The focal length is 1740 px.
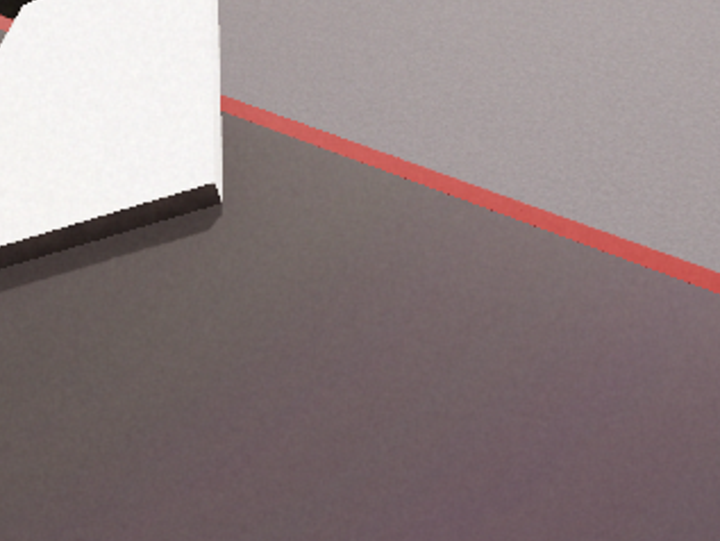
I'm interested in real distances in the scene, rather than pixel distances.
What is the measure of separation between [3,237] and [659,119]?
67.86 inches

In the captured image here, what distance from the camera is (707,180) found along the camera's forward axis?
174.4 centimetres

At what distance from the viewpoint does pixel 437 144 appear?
6.285 feet

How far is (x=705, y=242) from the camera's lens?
1.674 meters

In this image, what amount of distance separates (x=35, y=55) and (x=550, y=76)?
179.9cm

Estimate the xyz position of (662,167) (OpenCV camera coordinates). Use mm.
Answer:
(302, -103, 1780)

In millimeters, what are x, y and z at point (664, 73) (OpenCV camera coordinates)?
(325, -210, 1904)

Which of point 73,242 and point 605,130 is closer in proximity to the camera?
point 73,242

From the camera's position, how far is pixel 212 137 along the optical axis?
0.164 metres

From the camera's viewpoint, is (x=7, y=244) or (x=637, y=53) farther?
(x=637, y=53)

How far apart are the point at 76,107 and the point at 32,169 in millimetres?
10

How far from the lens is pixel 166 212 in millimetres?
160

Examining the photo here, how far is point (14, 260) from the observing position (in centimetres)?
16.1

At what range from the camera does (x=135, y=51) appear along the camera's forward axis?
7.14 inches

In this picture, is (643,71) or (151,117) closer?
(151,117)

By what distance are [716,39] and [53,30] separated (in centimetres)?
180.0

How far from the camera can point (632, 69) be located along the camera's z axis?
1926mm
